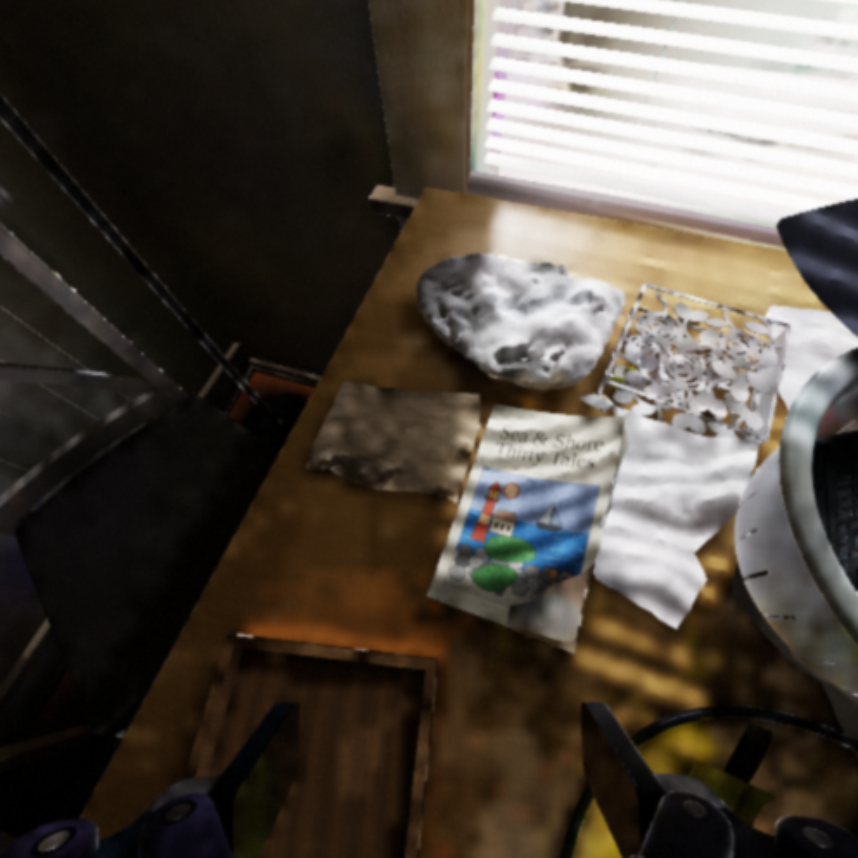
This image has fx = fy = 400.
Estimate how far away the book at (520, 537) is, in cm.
36.1
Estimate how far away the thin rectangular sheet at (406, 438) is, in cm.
42.1
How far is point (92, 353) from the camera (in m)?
0.881
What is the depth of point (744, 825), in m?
0.079
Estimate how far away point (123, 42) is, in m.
0.580
